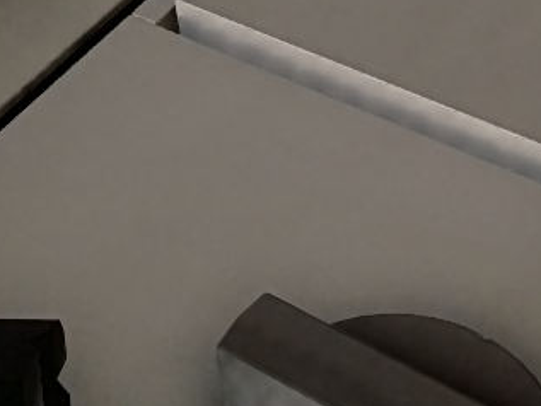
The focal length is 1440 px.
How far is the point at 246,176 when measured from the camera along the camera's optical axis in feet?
0.70

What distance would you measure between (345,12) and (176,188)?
4.4cm

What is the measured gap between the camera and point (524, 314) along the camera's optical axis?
0.19m

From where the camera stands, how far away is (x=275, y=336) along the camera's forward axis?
16.2cm

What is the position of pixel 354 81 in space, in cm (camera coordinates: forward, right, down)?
(22.6, 1.3, -1.9)

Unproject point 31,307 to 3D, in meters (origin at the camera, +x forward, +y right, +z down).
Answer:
(0.201, -0.032, 0.014)

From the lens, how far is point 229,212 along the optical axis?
0.687ft

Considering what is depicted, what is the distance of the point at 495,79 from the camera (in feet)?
0.72

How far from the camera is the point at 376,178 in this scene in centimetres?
21.2

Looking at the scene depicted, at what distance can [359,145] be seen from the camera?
0.22 m

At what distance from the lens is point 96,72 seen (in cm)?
23.2

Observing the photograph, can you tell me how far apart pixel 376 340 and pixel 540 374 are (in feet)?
0.09

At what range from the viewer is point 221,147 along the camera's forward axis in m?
0.22

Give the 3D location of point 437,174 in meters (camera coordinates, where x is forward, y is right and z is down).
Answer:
(0.211, 0.025, -0.004)
